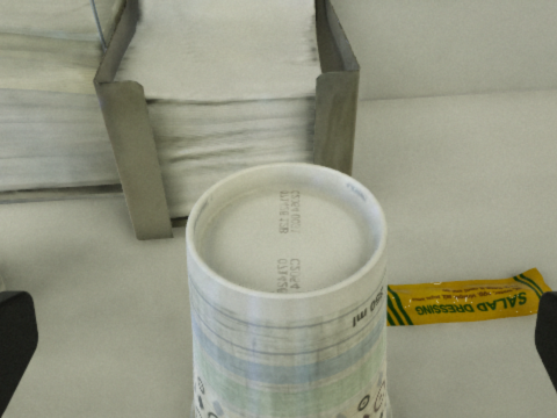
distance between the napkin holder at <143, 207> and the yellow packet at <482, 308>: 20.7cm
closest between the point at <356, 366> and the napkin holder at <143, 207>: the point at <356, 366>
camera range to the yellow packet at <482, 308>: 28.8cm
estimated depth of the point at <384, 256>: 14.9cm
